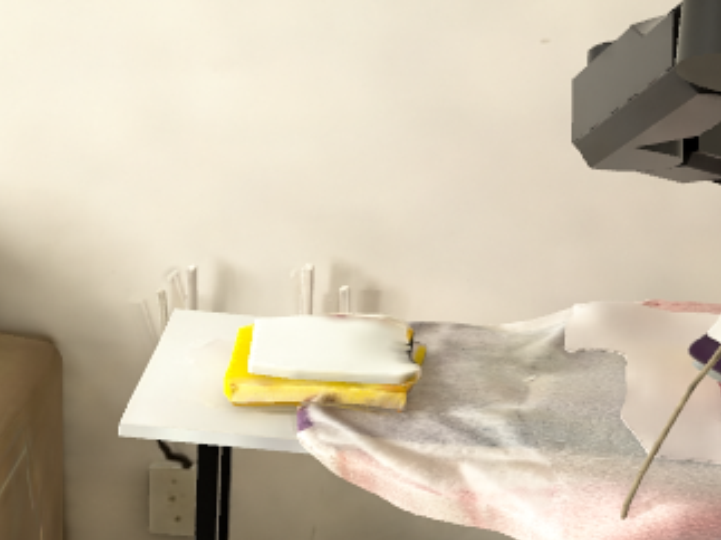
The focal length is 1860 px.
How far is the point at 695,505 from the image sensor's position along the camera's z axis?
1833mm

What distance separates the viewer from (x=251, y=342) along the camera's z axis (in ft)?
6.840

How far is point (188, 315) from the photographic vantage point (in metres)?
2.213

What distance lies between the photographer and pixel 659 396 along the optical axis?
2052 millimetres

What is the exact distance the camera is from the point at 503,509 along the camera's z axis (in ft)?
6.188

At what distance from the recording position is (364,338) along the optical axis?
6.798 feet

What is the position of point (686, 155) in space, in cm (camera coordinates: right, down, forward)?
(30.3, -10.7, 172.2)

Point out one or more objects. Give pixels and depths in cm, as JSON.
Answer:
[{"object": "folded white cloth", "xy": [304, 346], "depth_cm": 204.1}]

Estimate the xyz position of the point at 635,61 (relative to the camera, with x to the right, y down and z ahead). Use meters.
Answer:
(0.226, -0.172, 1.526)

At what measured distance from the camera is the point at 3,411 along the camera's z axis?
238.5 centimetres

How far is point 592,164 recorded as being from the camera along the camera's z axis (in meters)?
1.731
